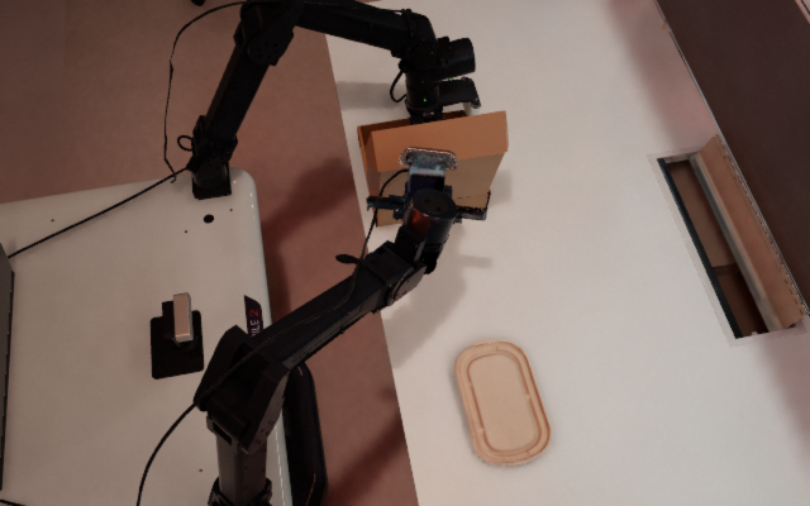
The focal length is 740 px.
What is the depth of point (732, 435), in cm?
115.5
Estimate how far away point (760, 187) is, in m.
1.31
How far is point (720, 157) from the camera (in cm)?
135.6
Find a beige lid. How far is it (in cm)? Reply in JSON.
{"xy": [503, 404], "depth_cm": 117.3}
